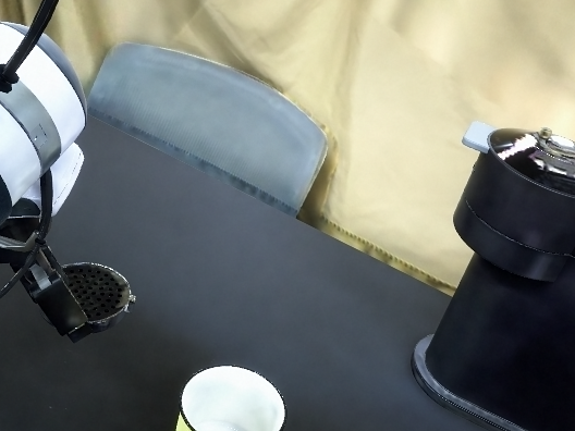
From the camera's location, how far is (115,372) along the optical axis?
70.3cm

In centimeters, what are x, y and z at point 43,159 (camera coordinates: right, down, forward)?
(-15.3, -3.5, 43.0)

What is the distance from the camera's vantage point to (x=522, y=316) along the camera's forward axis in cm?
69.8

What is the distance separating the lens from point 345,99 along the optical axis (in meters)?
1.14

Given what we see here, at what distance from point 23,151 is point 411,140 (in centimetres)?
72.6

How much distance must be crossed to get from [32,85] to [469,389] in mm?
569

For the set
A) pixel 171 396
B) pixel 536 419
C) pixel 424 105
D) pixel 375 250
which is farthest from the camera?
pixel 375 250

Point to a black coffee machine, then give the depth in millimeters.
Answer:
(549,360), 707 millimeters

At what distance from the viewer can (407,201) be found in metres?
1.06

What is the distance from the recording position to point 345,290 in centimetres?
91.4

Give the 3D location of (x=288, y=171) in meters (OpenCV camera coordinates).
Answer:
(0.001, -0.075, 1.170)

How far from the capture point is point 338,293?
0.90 meters

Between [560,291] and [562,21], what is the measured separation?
367 mm

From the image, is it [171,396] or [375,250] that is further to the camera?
[375,250]

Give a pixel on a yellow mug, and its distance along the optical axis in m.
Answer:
[224, 396], 0.646 m

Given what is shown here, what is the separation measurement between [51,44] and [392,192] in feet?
2.36

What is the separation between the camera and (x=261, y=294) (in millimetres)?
865

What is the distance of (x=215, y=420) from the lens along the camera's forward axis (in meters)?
0.66

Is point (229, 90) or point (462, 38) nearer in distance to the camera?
point (462, 38)
